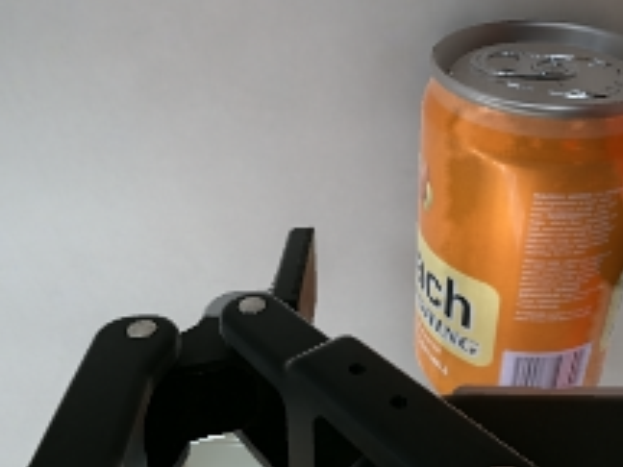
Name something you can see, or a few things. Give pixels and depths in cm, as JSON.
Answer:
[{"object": "orange can", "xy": [552, 116], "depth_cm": 11.7}]

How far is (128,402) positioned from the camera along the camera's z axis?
0.312ft

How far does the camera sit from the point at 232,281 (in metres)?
0.224

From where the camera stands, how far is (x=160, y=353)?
106mm

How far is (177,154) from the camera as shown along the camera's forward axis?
19.5 cm

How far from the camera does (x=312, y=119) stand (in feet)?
0.599

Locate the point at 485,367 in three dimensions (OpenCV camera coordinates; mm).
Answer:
(46, 34, 160)

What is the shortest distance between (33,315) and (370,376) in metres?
0.190

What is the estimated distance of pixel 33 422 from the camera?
0.933 feet

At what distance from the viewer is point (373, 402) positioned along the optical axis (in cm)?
8.5

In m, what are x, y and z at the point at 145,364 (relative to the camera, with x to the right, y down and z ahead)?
(-0.025, 0.020, 0.103)

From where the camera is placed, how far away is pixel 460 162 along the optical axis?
0.436 feet
